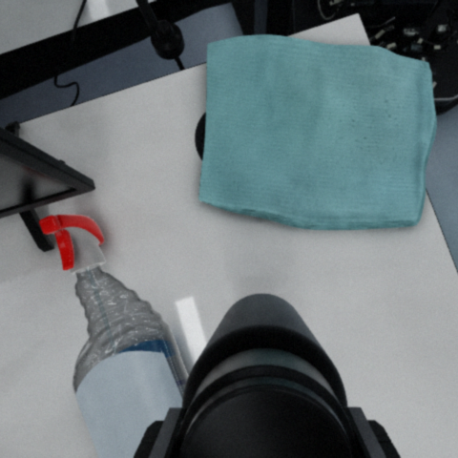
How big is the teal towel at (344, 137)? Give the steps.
True size ≈ 25.1 cm
Endpoints: (205, 122), (432, 147)
Apparent size = √((432 − 205)² + (147 − 122)²) = 228 px
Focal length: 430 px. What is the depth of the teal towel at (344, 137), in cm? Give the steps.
Distance = focal length × true size ÷ apparent size = 430 × 25.1 ÷ 228 = 47.3 cm
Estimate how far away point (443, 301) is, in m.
0.474
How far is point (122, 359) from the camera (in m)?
0.403
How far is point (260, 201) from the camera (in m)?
0.471
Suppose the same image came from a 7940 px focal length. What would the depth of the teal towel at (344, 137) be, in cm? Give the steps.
Distance = focal length × true size ÷ apparent size = 7940 × 25.1 ÷ 228 = 874.1 cm
